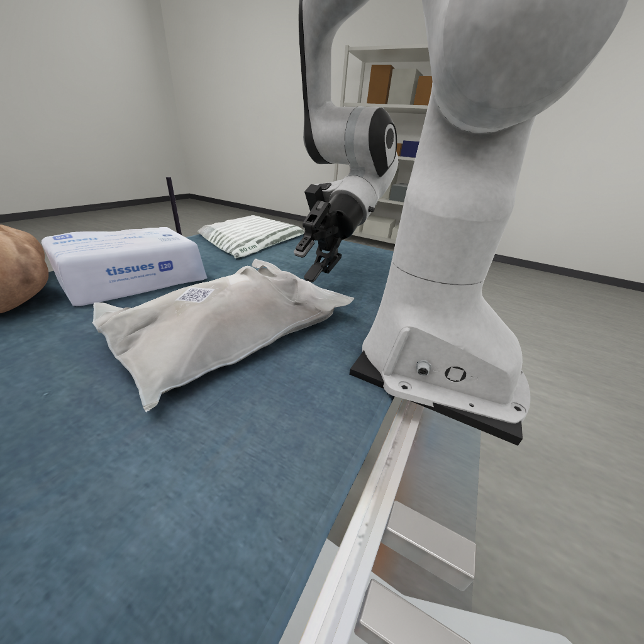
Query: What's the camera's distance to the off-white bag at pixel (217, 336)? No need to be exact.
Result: 37 centimeters
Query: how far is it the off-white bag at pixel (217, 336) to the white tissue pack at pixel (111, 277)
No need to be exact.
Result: 27 centimeters
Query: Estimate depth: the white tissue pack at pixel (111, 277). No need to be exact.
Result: 49 centimeters
